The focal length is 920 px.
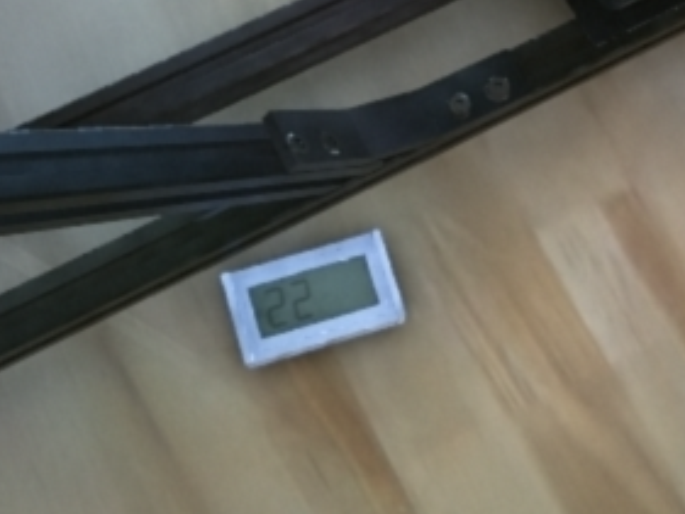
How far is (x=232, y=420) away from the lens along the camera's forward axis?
32.9 centimetres

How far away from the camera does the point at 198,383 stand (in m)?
0.33

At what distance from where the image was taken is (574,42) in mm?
347

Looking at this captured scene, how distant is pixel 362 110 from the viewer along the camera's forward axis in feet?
1.05

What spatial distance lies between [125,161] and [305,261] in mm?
93

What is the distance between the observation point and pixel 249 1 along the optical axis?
0.37 metres

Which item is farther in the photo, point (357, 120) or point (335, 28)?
point (335, 28)

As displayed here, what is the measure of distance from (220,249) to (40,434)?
0.09m

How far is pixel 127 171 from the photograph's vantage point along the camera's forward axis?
24.5 centimetres

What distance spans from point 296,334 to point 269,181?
6.1 centimetres

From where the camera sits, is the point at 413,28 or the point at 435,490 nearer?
the point at 435,490

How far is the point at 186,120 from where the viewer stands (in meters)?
0.35

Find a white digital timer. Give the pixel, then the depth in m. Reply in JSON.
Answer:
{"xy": [332, 293], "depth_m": 0.327}

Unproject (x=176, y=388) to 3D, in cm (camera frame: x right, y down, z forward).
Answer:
(-5.9, 4.7, 33.2)

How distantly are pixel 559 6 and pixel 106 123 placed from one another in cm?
18.4

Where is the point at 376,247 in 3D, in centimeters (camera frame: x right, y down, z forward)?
(1.2, -0.4, 32.8)

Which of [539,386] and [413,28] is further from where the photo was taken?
[413,28]

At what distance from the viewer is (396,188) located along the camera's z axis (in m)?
0.35
